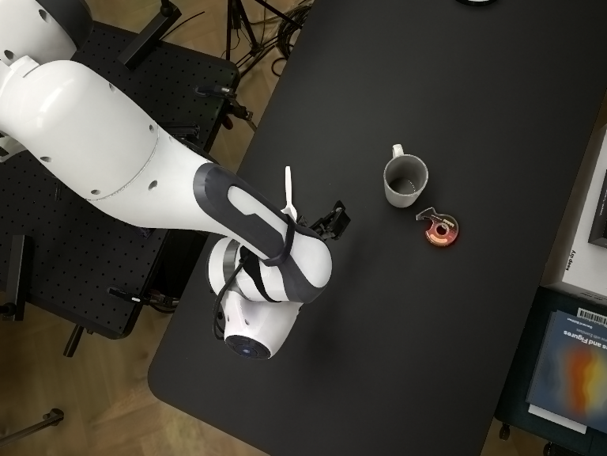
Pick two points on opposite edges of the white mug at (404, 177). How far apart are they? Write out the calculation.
Real span ~ 8.3 cm
Edge pixels: (384, 170), (425, 185)
Span in the image = sqrt((425 - 384)**2 + (185 - 170)**2) = 44 px
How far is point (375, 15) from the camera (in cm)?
116.2
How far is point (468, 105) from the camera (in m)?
1.089
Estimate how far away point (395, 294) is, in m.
1.028
